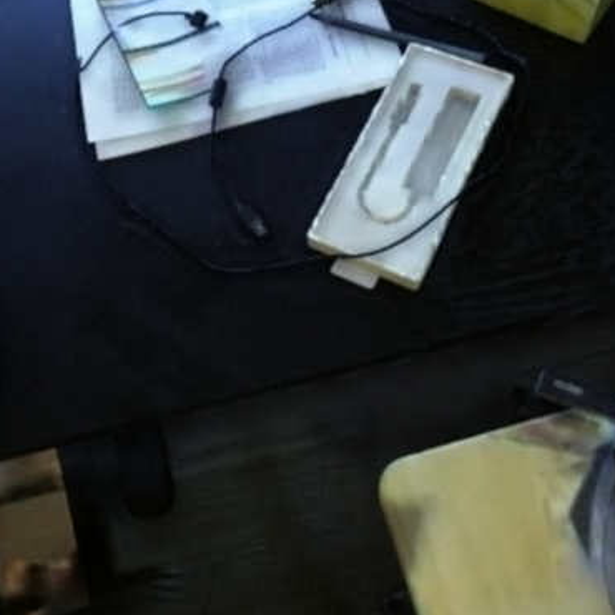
The estimated depth of the white long box at (x=404, y=183) from the camera is 68 centimetres.
The distance from the camera to the surface at (x=579, y=35) comes out to 72 centimetres.
The range from the camera to the surface at (x=301, y=580) is 128 centimetres.
From the viewpoint of this photo, the surface at (x=309, y=351) is 64 centimetres away.
Along the camera's viewing axis, the surface at (x=127, y=206) is 70 centimetres out.
